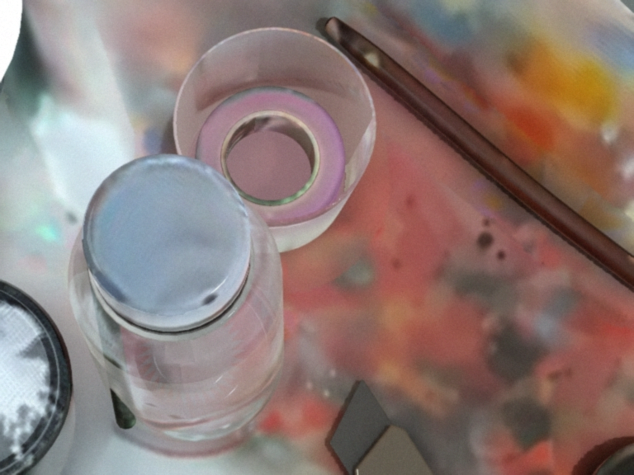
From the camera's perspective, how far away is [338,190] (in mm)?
692

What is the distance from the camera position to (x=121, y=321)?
578 millimetres

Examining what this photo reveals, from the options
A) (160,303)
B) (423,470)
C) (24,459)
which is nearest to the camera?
(160,303)

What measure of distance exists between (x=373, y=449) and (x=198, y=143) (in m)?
0.099

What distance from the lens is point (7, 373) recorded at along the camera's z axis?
64.0 cm

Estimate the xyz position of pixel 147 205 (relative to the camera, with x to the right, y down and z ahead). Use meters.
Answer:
(-0.039, -0.007, 0.558)

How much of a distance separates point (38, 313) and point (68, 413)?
1.08 inches

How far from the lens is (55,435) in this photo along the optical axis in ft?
2.091

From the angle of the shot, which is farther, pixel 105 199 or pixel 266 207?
pixel 266 207

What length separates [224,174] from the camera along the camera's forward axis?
2.259 feet

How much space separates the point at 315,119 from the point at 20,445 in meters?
0.131

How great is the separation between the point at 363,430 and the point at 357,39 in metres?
0.115

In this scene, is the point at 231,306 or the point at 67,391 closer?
the point at 231,306

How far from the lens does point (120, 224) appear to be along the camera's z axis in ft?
1.825

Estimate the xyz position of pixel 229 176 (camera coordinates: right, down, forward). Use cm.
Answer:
(-2.5, -1.7, 68.9)

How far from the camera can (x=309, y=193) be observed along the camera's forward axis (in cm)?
68.9

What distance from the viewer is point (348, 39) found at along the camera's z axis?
0.715m
